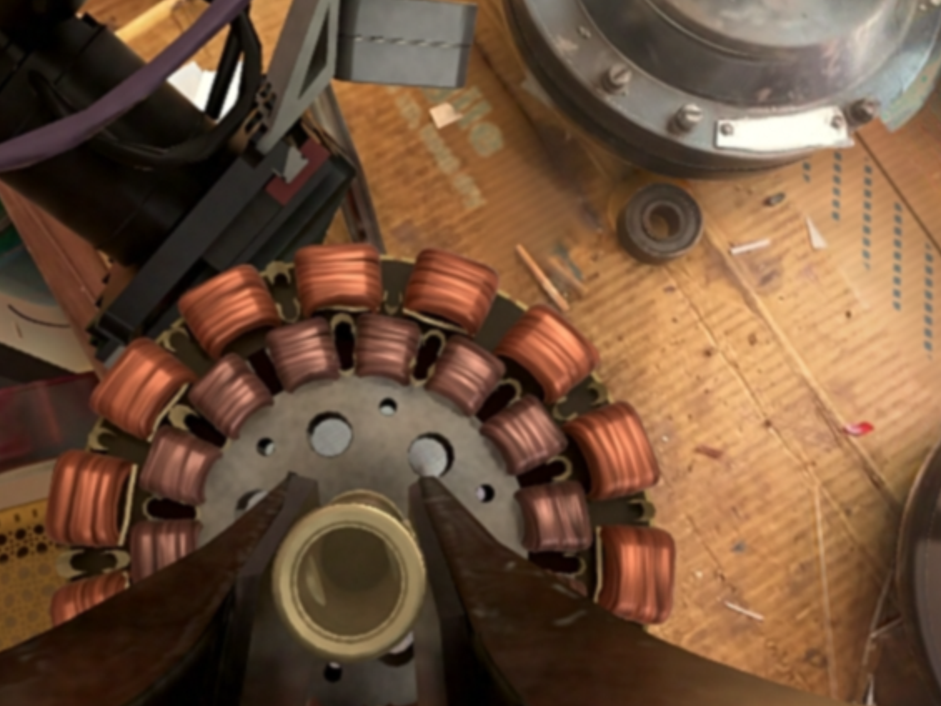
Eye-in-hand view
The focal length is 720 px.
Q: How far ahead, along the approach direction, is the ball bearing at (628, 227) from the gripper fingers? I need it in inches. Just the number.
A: 7.8
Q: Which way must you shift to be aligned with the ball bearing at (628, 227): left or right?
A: right
